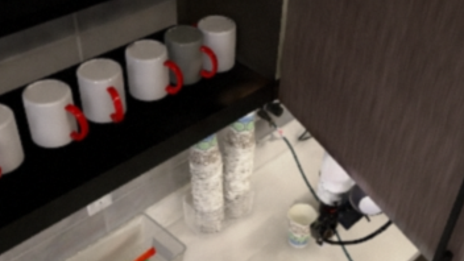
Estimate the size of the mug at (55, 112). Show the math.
Physical size ~ 12.1 cm
Edge pixels: (47, 79), (63, 144)
Apparent size = sqrt((63 - 47)**2 + (144 - 79)**2) = 67 px
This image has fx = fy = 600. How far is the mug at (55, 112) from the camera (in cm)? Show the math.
Distance from the camera = focal length * physical size / apparent size = 600 * 12.1 / 67 = 108.4 cm
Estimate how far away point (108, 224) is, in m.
1.658
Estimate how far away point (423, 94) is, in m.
0.914
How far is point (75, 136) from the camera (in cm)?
109.4
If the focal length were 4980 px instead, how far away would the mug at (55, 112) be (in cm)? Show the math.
Distance from the camera = focal length * physical size / apparent size = 4980 * 12.1 / 67 = 899.4 cm
